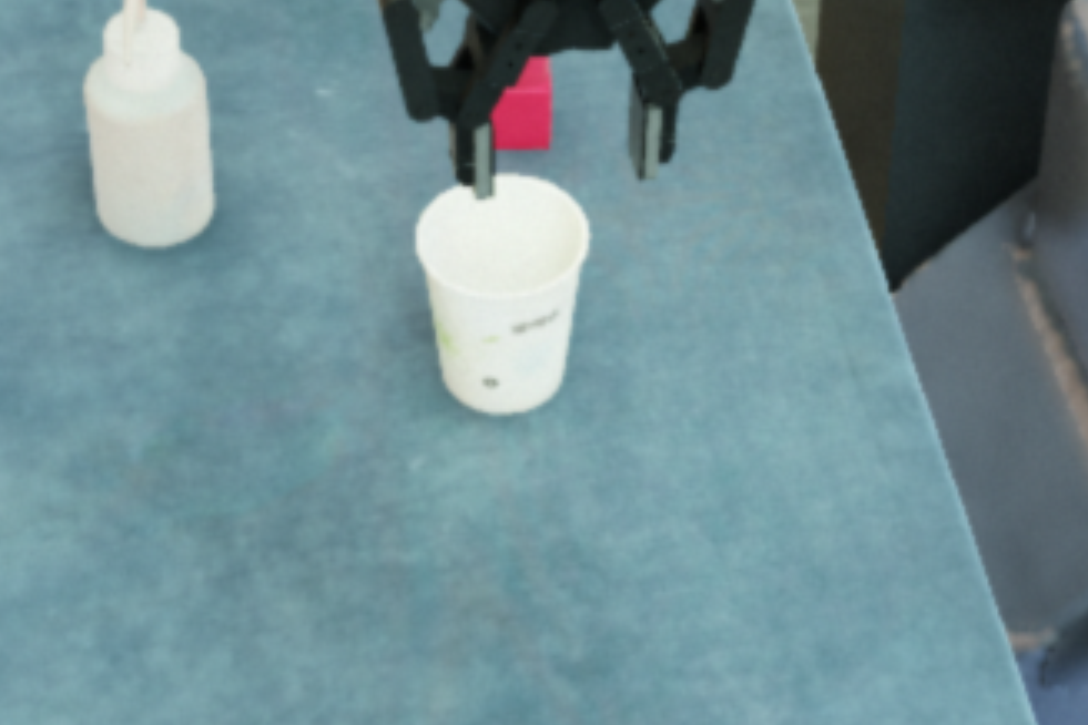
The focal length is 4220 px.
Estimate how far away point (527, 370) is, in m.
1.827
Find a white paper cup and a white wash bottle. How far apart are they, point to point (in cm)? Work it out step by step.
White paper cup: at (467, 241), depth ~ 184.2 cm
White wash bottle: at (158, 138), depth ~ 185.2 cm
Offset in the image plane ~ 14.4 cm
Depth offset = 185.2 - 184.2 = 1.0 cm
Straight-line distance = sqrt(offset in the image plane**2 + depth offset**2) = sqrt(14.4**2 + 1.0**2) = 14.4 cm
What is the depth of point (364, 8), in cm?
201.8
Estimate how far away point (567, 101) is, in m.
1.984
